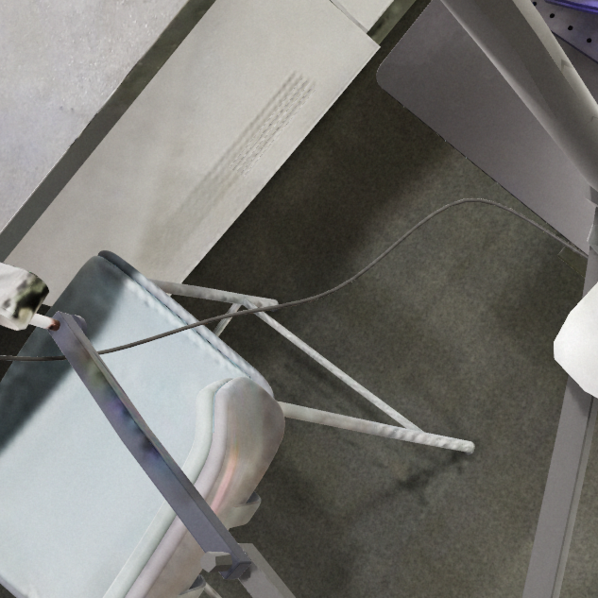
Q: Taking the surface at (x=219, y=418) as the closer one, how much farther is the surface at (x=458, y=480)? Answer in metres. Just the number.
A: 0.80
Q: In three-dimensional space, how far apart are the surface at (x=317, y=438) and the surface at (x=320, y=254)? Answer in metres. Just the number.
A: 0.35
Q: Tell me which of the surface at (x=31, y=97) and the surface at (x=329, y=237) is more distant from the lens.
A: surface at (x=329, y=237)
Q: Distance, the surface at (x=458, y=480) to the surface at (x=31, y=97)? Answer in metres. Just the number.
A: 1.07
